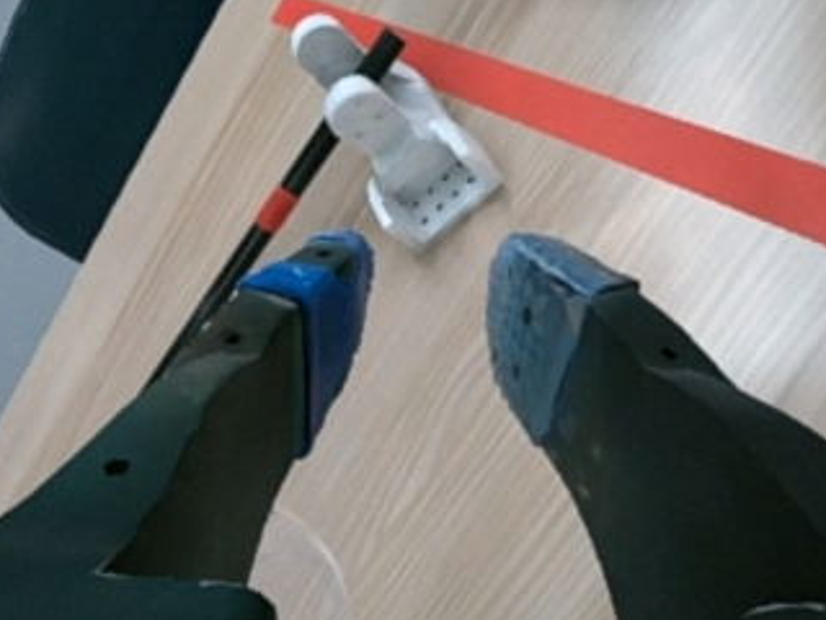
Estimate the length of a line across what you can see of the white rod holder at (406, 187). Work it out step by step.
Actual size ≈ 10.0 cm
Edge pixels: (295, 28), (459, 219)
Apparent size = sqrt((459 - 295)^2 + (219 - 28)^2) = 252 px
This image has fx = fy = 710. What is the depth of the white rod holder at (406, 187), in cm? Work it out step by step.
Depth = focal length * actual size / apparent size = 710 * 10.0 / 252 = 28.2 cm
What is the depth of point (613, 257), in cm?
23.4
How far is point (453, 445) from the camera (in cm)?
25.5
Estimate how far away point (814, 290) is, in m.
0.192
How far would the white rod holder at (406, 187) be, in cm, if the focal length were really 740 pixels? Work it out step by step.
Depth = focal length * actual size / apparent size = 740 * 10.0 / 252 = 29.4 cm
